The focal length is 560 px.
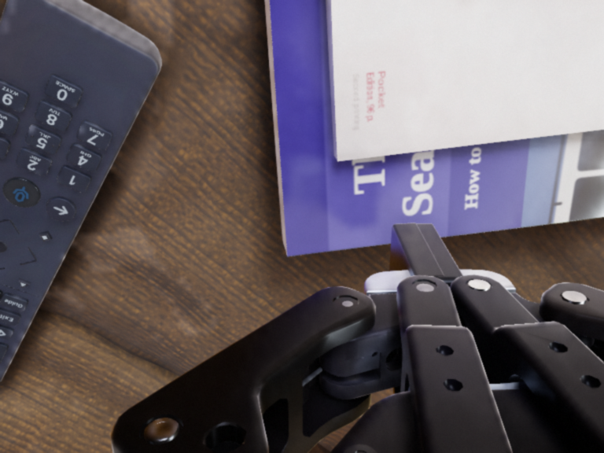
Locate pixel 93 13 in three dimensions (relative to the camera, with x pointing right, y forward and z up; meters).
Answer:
(-0.063, 0.167, 0.064)

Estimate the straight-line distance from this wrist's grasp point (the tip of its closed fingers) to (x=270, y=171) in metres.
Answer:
0.067

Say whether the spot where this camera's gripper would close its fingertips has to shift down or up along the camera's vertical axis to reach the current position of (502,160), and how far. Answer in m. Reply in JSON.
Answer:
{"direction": "up", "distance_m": 0.031}

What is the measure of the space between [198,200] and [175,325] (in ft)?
0.217

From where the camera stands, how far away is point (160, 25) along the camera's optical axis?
0.181 metres

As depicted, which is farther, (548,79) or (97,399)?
(97,399)

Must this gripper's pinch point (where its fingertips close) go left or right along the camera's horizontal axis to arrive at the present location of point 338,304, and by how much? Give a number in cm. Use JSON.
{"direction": "left", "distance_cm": 2.5}

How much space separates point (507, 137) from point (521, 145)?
1.2 centimetres

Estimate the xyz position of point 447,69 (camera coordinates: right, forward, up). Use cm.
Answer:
(4.4, 16.8, 4.7)

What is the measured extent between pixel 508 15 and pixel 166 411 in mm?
144

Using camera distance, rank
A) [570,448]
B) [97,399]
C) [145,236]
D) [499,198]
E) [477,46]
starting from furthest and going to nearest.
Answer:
[97,399] > [145,236] > [499,198] > [477,46] > [570,448]

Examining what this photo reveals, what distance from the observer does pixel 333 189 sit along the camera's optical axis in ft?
0.601

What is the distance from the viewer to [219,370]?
0.312 feet

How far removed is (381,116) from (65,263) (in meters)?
0.145

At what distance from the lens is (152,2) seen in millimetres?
177

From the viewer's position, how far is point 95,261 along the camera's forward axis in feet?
0.755

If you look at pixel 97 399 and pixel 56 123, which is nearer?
pixel 56 123

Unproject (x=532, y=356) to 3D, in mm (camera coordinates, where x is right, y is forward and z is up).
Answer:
(38, 91, -21)

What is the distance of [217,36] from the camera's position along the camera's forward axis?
0.183 metres

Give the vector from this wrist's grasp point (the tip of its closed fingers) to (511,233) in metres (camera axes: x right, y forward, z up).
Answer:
(0.059, 0.074, 0.005)

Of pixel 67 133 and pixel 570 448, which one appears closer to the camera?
pixel 570 448

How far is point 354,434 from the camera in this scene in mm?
84

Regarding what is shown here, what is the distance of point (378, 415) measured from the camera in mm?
88

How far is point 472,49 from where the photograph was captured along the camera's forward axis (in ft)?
0.545

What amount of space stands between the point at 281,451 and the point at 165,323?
15.4 cm

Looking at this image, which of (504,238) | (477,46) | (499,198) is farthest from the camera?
(504,238)

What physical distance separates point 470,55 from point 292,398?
117mm
